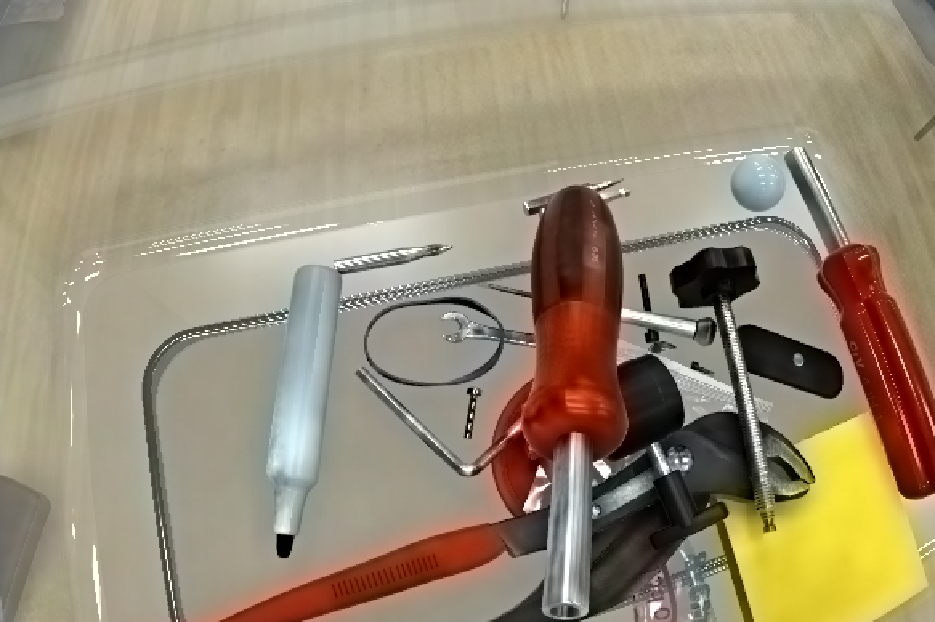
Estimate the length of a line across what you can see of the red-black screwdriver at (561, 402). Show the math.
Real span ~ 2.6 cm
Edges: (526, 402), (623, 402)
Span in pixels = 623 - 526 = 97 px
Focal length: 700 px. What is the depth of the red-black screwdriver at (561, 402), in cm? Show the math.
Distance = focal length * real span / span in pixels = 700 * 2.6 / 97 = 18.8 cm
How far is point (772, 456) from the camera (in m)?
0.21
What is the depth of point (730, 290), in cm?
23.8
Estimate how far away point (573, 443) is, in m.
0.17
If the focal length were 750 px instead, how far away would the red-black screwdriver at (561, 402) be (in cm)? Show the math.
Distance = focal length * real span / span in pixels = 750 * 2.6 / 97 = 20.1 cm
